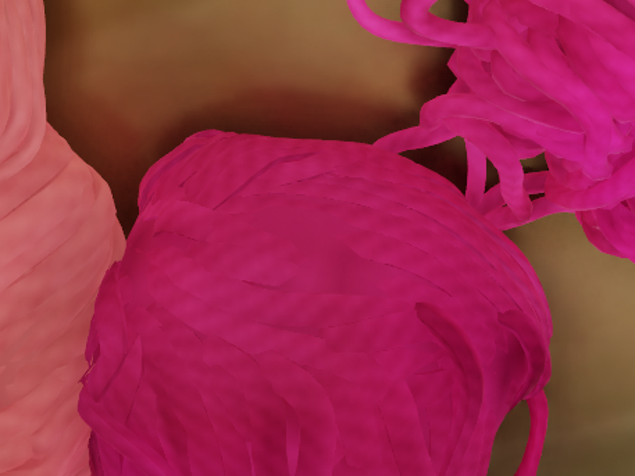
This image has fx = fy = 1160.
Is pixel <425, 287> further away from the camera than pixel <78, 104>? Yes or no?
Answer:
no
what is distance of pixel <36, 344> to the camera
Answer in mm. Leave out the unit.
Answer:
111
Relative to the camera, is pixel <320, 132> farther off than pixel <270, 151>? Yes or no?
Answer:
yes
